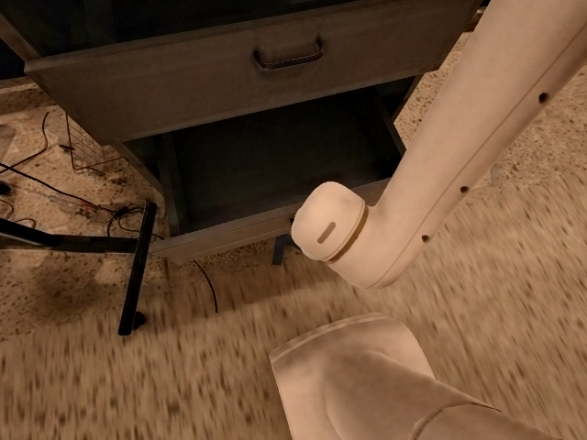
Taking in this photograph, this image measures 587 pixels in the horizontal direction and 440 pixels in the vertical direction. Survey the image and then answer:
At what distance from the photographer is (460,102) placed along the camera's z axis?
21.5cm

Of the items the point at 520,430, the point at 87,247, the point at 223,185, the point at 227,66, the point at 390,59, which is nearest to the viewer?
the point at 520,430

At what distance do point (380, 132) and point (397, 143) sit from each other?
0.213 feet

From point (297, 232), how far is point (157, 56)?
28.0 cm

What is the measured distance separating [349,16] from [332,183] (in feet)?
0.82

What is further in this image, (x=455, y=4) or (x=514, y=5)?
(x=455, y=4)

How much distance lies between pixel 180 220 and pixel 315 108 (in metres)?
0.46

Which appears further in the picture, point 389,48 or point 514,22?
point 389,48

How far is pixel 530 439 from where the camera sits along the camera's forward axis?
0.669ft

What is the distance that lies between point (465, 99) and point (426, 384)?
1.066 feet

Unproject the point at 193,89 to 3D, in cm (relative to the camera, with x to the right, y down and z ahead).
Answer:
(-14.5, -18.9, 38.9)

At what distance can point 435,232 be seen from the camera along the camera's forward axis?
26.0 cm

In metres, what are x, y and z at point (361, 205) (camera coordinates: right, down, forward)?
(0.066, -0.014, 0.267)

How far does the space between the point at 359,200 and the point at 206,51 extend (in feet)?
0.89

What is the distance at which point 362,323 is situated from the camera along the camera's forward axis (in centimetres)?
75.7

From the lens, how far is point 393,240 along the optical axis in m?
0.25

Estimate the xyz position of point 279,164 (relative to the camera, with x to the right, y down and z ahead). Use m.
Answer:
(-0.037, -0.138, 0.676)

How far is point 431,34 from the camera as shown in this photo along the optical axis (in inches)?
17.05

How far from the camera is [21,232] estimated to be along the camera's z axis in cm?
75.8

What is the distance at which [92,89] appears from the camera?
0.34 meters

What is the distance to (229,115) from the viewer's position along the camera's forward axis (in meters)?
0.46

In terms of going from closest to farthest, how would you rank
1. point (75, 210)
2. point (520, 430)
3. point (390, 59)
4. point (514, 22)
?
point (514, 22) < point (520, 430) < point (390, 59) < point (75, 210)

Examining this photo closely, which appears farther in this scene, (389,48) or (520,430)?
(389,48)
